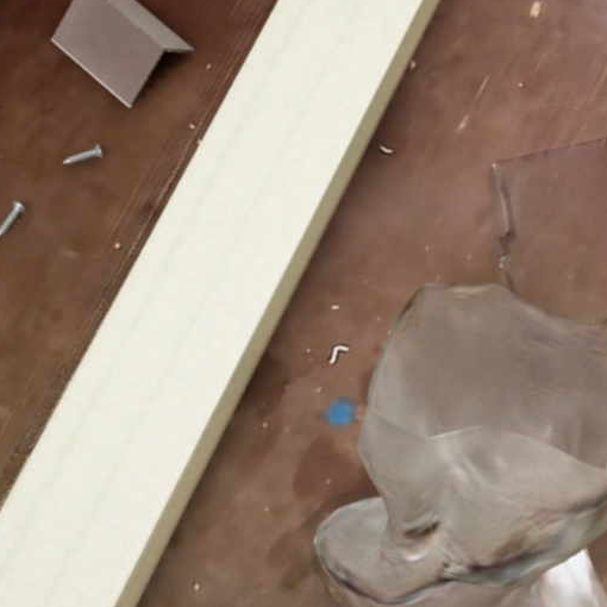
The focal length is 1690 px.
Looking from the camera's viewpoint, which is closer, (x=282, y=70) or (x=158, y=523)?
(x=158, y=523)

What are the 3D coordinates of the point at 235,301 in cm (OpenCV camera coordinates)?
(-3.1, -0.1, 75.7)

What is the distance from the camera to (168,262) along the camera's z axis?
765 mm

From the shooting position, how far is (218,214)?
77.4 cm

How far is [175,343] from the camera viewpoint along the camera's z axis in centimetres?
74.9

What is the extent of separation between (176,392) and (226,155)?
11.9 cm

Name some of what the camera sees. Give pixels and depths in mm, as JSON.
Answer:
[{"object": "grey metal angle bracket", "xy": [88, 30], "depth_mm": 849}, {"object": "long cream-white beam", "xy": [202, 362], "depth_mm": 745}, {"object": "crumpled translucent bag", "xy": [544, 451], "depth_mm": 645}]

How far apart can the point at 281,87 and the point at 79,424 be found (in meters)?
0.19

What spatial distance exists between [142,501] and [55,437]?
49 mm

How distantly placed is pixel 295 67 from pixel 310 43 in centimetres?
1.5

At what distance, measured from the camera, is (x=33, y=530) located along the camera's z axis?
0.72 meters

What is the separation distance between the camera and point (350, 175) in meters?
0.82

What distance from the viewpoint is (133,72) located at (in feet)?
2.75

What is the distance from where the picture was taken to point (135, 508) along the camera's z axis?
28.31 inches

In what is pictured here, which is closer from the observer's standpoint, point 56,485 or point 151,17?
point 56,485

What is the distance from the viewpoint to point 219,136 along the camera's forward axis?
791 mm

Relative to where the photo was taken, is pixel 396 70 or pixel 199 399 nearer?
pixel 199 399

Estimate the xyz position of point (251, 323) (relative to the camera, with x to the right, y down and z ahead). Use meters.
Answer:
(-0.023, 0.009, 0.752)
